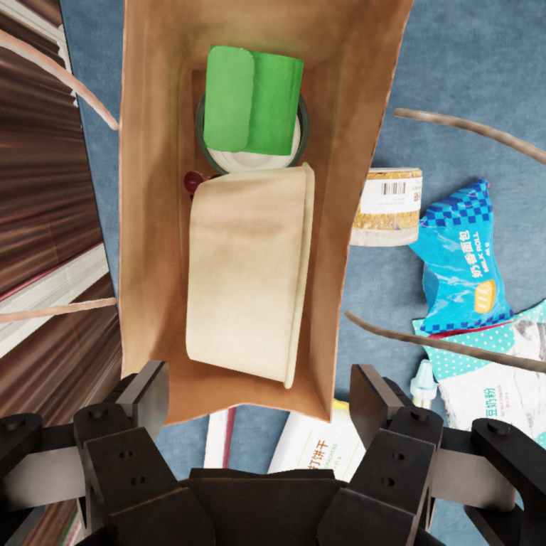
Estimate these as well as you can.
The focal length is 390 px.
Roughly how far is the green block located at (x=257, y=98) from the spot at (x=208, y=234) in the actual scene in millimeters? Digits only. 130
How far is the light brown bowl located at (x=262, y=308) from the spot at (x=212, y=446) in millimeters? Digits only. 366
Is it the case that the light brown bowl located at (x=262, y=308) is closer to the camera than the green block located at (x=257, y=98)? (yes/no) yes
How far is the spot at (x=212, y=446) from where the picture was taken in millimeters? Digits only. 478
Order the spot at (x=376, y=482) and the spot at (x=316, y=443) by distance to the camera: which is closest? spot at (x=376, y=482)
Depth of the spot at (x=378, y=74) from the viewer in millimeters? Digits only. 166
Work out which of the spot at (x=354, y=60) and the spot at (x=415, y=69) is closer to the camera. spot at (x=354, y=60)
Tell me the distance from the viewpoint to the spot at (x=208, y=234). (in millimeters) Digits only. 175
